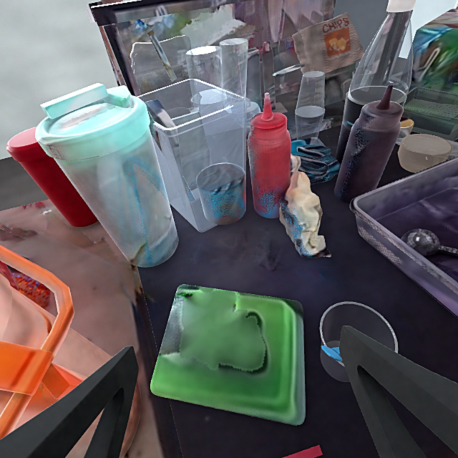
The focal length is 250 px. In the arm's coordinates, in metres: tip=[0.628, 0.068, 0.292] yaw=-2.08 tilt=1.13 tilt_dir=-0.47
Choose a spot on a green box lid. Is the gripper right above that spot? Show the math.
Green box lid: at (256, 379)
Where the gripper would land: (257, 417)
Error right in the picture ≈ 0.003 m
Error up in the picture ≈ 0.033 m
Picture right, in the arm's axes = (cos(yaw), sin(yaw)) = (cos(-2.08), sin(-2.08)) = (-0.487, -0.873)
Picture up, in the arm's axes = (-sin(yaw), cos(yaw)) = (0.873, -0.487)
Move = error right × picture right + error up × picture up = 0.003 × (-0.487, -0.873) + 0.033 × (0.873, -0.487) = (0.027, -0.019) m
Target = tip + move = (0.628, 0.068) + (0.027, -0.019) = (0.655, 0.049) m
Length of the move = √(0.027² + (-0.019)²) = 0.033 m
Lined up (within 0.02 m)? 0.033 ≥ 0.02, so no
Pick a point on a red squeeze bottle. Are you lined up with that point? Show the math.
Red squeeze bottle: at (278, 172)
Where the gripper would land: (257, 417)
Error right in the picture ≈ 0.069 m
Error up in the picture ≈ 0.284 m
Picture right, in the arm's axes = (cos(yaw), sin(yaw)) = (cos(-2.08), sin(-2.08)) = (-0.487, -0.873)
Picture up, in the arm's axes = (-sin(yaw), cos(yaw)) = (0.873, -0.487)
Move = error right × picture right + error up × picture up = 0.069 × (-0.487, -0.873) + 0.284 × (0.873, -0.487) = (0.214, -0.199) m
Target = tip + move = (0.628, 0.068) + (0.214, -0.199) = (0.842, -0.131) m
Length of the move = √(0.214² + (-0.199)²) = 0.292 m
Lined up (within 0.02 m)? 0.292 ≥ 0.02, so no
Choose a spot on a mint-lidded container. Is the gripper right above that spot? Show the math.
Mint-lidded container: at (144, 215)
Where the gripper would land: (257, 417)
Error right in the picture ≈ -0.121 m
Error up in the picture ≈ 0.213 m
Picture right, in the arm's axes = (cos(yaw), sin(yaw)) = (cos(-2.08), sin(-2.08)) = (-0.487, -0.873)
Picture up, in the arm's axes = (-sin(yaw), cos(yaw)) = (0.873, -0.487)
Move = error right × picture right + error up × picture up = -0.121 × (-0.487, -0.873) + 0.213 × (0.873, -0.487) = (0.245, 0.002) m
Target = tip + move = (0.628, 0.068) + (0.245, 0.002) = (0.873, 0.070) m
Length of the move = √(0.245² + 0.002²) = 0.245 m
Lined up (within 0.02 m)? 0.245 ≥ 0.02, so no
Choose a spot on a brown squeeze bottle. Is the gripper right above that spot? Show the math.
Brown squeeze bottle: at (373, 119)
Where the gripper would land: (257, 417)
Error right in the picture ≈ 0.205 m
Error up in the picture ≈ 0.307 m
Picture right, in the arm's axes = (cos(yaw), sin(yaw)) = (cos(-2.08), sin(-2.08)) = (-0.487, -0.873)
Picture up, in the arm's axes = (-sin(yaw), cos(yaw)) = (0.873, -0.487)
Move = error right × picture right + error up × picture up = 0.205 × (-0.487, -0.873) + 0.307 × (0.873, -0.487) = (0.168, -0.328) m
Target = tip + move = (0.628, 0.068) + (0.168, -0.328) = (0.796, -0.260) m
Length of the move = √(0.168² + (-0.328)²) = 0.369 m
Lined up (within 0.02 m)? 0.369 ≥ 0.02, so no
